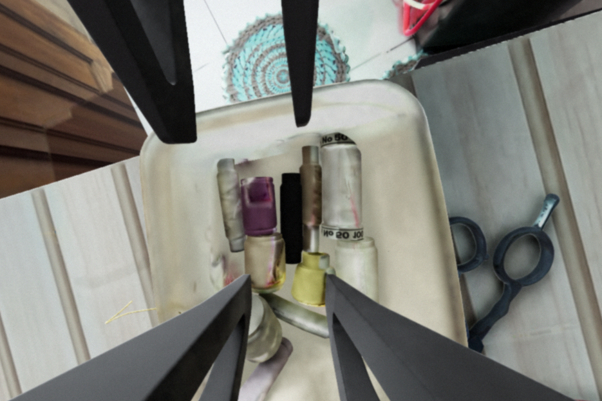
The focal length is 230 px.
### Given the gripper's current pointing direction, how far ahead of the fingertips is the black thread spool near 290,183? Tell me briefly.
About 3.6 centimetres, forward only.

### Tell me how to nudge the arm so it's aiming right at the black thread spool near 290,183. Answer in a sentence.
The move is 0.1 centimetres to the right and 3.5 centimetres up.

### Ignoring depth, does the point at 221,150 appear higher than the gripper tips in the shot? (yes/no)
Yes.

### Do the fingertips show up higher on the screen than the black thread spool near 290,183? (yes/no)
No.

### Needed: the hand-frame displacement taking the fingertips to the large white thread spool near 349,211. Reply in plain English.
About 2.8 centimetres to the right, 2.5 centimetres up and 2.1 centimetres forward.

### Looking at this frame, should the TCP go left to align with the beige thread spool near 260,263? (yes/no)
yes

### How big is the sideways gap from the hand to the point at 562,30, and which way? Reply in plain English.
13.4 centimetres to the right to line up with the point at 562,30.

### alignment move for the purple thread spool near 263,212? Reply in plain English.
1.2 centimetres to the left and 2.2 centimetres up in the gripper's own frame.

